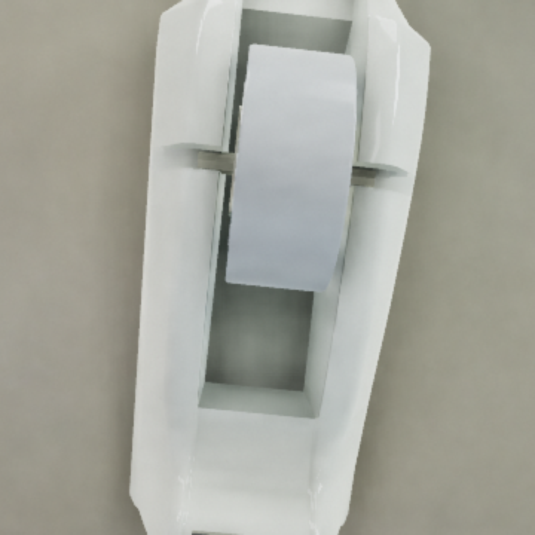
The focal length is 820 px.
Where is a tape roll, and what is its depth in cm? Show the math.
Location: (302, 158)
Edges: (281, 288), (306, 50)
Apparent size = sqrt((306 - 281)**2 + (288 - 50)**2) = 239 px
Real size ~ 4.1 cm
Distance = focal length * real size / apparent size = 820 * 4.1 / 239 = 14.1 cm
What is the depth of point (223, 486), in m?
0.158
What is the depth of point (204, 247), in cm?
14.4
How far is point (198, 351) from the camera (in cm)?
15.2
